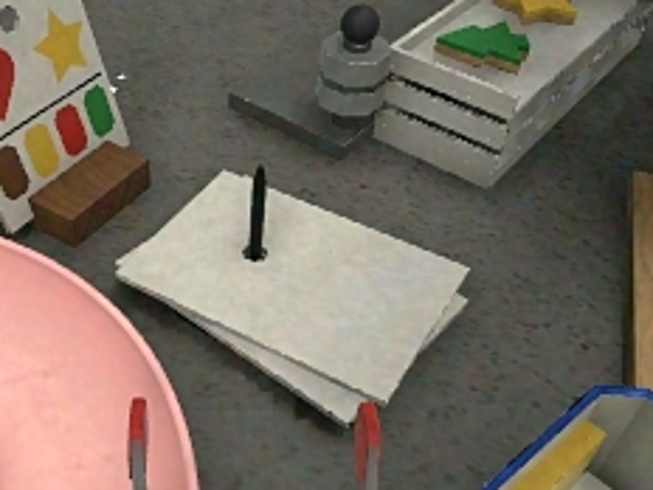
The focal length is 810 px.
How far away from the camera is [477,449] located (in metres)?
0.256

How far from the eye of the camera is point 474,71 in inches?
13.86

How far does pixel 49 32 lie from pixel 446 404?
197 mm

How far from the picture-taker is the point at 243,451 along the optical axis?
0.800 feet

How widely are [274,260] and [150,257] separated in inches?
1.75

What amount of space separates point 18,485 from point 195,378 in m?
0.069

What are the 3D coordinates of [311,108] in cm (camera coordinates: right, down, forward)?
(-0.8, -6.1, 37.3)

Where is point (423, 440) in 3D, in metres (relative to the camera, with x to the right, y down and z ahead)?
(0.030, 0.062, 0.256)

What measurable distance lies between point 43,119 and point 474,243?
0.572 feet

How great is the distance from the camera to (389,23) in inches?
17.28

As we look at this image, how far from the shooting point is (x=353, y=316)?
0.273m

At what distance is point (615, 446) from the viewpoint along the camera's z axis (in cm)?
23.4

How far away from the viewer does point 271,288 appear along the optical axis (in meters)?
0.279

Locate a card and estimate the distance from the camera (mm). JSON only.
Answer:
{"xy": [327, 398], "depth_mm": 250}

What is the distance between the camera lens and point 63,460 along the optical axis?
0.224 m
